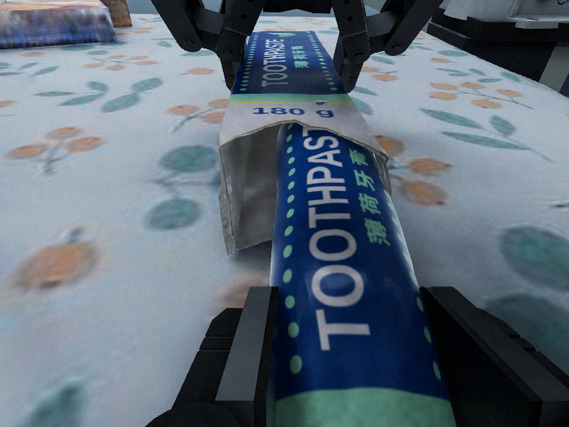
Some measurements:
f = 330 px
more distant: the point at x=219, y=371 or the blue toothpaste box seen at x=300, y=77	the blue toothpaste box seen at x=300, y=77
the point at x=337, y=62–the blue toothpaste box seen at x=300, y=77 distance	49 millimeters
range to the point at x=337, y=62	191 millimeters
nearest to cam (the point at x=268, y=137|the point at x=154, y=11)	the point at x=268, y=137
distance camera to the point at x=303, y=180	98 millimeters
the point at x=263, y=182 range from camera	152 millimeters
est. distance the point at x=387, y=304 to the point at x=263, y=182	95 millimeters
